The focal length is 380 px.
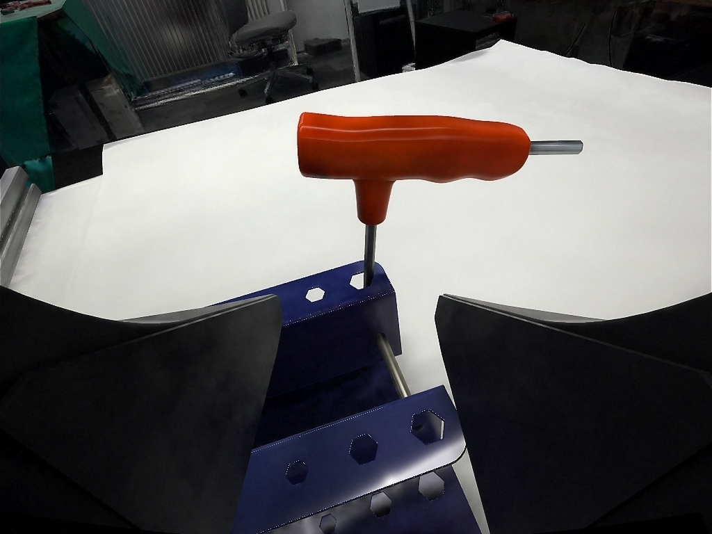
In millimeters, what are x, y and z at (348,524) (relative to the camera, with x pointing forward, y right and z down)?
(144, -3, 98)

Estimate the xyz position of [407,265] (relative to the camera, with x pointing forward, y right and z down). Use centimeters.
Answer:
(28.5, 3.9, -0.1)

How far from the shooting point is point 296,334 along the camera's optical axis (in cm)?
16.1

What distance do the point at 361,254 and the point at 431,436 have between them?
0.168 meters

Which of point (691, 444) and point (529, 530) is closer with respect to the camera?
point (691, 444)

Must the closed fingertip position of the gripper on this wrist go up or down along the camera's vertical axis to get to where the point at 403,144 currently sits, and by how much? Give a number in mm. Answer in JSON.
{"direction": "up", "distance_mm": 50}

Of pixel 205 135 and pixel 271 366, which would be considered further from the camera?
pixel 205 135

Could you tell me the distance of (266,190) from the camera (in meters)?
0.390

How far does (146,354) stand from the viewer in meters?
0.049

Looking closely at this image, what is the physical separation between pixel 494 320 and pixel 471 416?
0.030 m

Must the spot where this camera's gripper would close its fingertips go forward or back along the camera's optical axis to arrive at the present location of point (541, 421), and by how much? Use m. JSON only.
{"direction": "back", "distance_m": 0.065}

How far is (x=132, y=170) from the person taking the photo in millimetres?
466

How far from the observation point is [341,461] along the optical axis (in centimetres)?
11.6

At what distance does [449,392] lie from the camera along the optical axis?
211 mm

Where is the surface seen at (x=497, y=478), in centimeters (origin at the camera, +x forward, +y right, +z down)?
(7.7, 2.9, 4.3)

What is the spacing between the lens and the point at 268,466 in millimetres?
118

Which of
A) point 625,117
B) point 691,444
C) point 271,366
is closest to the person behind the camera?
point 691,444

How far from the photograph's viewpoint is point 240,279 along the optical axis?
300 millimetres

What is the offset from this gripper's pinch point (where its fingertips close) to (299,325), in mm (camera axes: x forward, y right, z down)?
(34, -25, 12)

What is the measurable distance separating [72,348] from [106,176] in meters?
0.523

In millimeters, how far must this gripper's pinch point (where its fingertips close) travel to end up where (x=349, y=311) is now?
38

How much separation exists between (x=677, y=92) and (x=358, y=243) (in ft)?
1.200

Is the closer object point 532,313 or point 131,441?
point 131,441

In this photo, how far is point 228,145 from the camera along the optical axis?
478 mm

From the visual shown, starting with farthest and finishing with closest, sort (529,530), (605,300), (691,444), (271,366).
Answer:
(605,300), (271,366), (529,530), (691,444)

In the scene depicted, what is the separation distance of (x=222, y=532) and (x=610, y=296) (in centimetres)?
25.3

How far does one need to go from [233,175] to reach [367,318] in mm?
316
